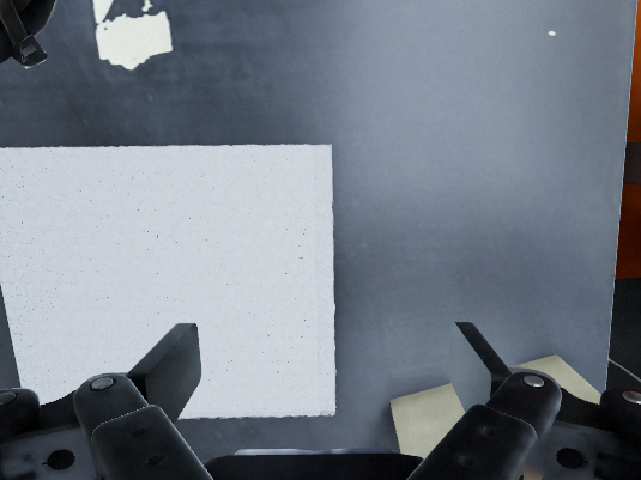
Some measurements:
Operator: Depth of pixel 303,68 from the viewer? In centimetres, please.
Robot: 28.2
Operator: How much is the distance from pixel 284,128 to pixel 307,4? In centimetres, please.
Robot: 8.2
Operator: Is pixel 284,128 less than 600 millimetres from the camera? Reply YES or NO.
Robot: YES
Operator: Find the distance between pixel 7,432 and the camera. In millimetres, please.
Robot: 84
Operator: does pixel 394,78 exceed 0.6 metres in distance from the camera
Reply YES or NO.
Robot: NO
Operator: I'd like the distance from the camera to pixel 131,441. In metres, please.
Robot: 0.069
